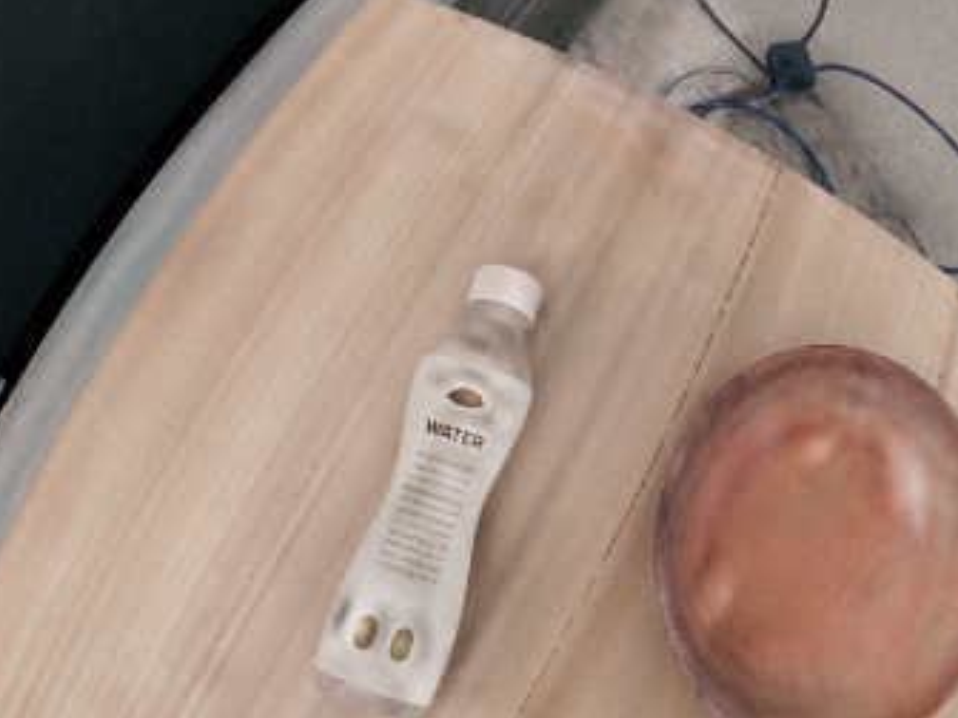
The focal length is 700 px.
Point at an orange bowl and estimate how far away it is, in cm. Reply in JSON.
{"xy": [836, 517], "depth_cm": 33.6}
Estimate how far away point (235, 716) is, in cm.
33.7
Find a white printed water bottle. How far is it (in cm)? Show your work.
Pixel: (423, 505)
Opposite edges: (364, 709), (498, 305)
Apparent span = √((498 - 364)² + (709 - 305)²) = 426 px
Real span ≈ 19.4 cm
Distance from the camera = focal length · real span / apparent span = 700 · 19.4 / 426 = 31.9 cm
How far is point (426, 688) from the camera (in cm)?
28.5
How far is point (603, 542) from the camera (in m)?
0.347
